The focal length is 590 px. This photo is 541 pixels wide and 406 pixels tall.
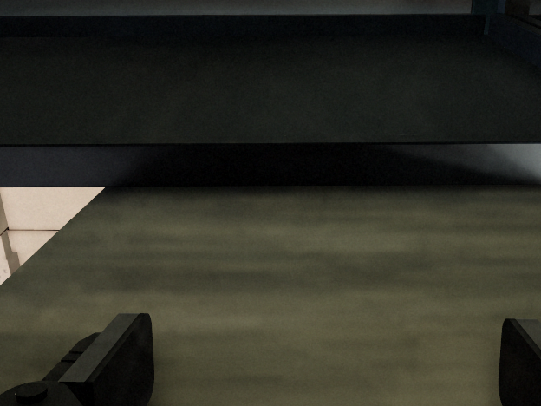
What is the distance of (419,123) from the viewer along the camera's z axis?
334mm

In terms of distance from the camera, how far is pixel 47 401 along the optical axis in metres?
0.102

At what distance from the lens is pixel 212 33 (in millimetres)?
599

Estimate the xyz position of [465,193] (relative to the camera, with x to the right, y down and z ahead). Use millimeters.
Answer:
(95, -5, 284)

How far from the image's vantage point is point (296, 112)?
35.8 cm

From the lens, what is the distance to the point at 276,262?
0.724ft

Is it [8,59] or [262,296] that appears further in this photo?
[8,59]

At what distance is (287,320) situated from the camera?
0.603 feet

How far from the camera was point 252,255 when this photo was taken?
227 mm

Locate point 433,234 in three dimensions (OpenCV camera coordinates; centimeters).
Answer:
(6.7, 1.3, 24.0)

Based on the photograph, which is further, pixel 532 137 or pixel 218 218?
pixel 532 137

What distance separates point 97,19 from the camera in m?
0.598

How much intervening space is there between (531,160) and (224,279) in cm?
17.1

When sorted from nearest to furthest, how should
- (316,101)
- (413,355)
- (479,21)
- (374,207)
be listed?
(413,355) < (374,207) < (316,101) < (479,21)

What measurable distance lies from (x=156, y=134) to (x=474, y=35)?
1.291 ft

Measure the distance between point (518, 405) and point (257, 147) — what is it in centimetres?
18.6

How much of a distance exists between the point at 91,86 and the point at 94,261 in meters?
0.230

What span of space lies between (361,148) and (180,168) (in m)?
0.089

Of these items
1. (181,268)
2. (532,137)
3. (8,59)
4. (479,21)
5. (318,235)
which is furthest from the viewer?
(479,21)

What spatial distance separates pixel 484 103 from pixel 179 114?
189mm

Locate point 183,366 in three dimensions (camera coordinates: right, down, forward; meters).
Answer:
(-0.024, 0.045, 0.165)

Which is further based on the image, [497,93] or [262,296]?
[497,93]

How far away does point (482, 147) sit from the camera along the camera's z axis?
0.935ft
